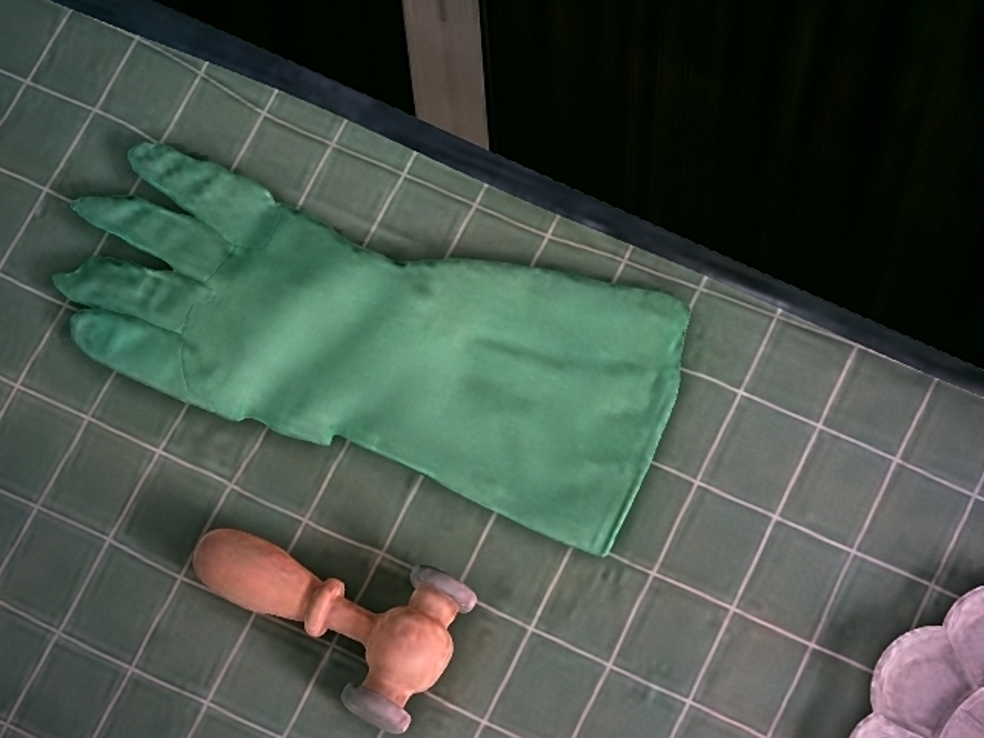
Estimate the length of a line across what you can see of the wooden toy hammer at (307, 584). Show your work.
Physical span ≈ 12.2 cm
Edge pixels: (219, 528), (443, 670)
Span in the image = √((443 − 219)² + (670 − 528)²) = 265 px
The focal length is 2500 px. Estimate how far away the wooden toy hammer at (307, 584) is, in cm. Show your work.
Distance from the camera = focal length × physical span / span in the image = 2500 × 12.2 / 265 = 115.1 cm
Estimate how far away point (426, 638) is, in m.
1.099
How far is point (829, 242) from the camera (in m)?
1.582
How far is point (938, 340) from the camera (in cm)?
160.4
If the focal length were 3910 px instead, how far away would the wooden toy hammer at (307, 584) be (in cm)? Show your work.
Distance from the camera = focal length × physical span / span in the image = 3910 × 12.2 / 265 = 180.0 cm
